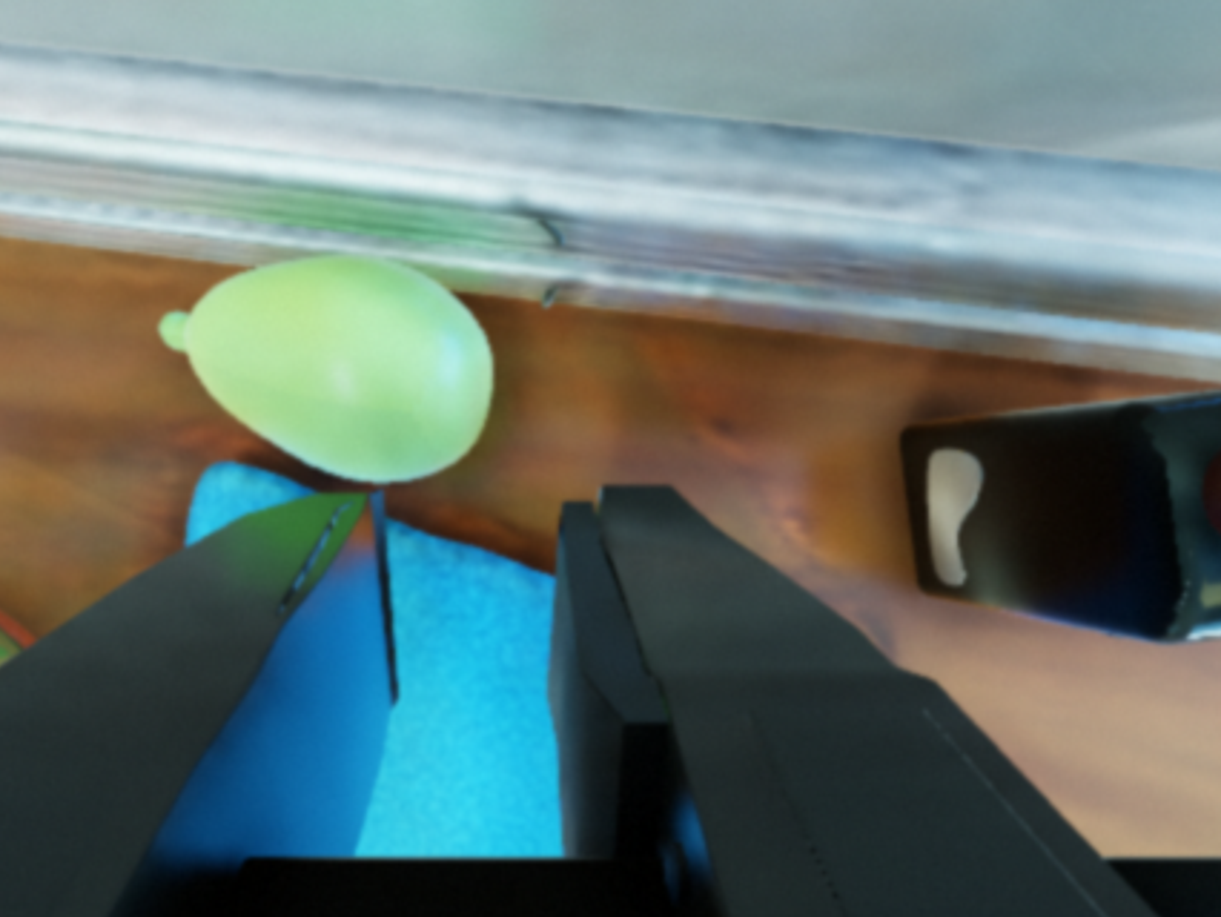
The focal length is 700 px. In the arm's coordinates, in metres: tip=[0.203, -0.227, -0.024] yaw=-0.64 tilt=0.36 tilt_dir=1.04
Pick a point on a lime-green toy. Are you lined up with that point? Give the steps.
Lime-green toy: at (339, 365)
Spot straight below the gripper: (489, 569)
Gap right in the image ~ -0.015 m
Gap up in the image ~ 0.025 m
Image right, in the arm's axes = (cos(yaw), sin(yaw)) = (cos(-0.64), sin(-0.64)) = (0.802, -0.597)
Image up, in the arm's axes = (-sin(yaw), cos(yaw)) = (0.597, 0.802)
Move = gap right * image right + gap up * image up = -0.015 * (0.802, -0.597) + 0.025 * (0.597, 0.802) = (0.003, 0.029) m
Goal = tip + move = (0.203, -0.227) + (0.003, 0.029) = (0.206, -0.198) m
Length of the move = sqrt(0.003**2 + 0.029**2) = 0.029 m
Lined up (within 0.02 m)? 0.029 >= 0.02, so no
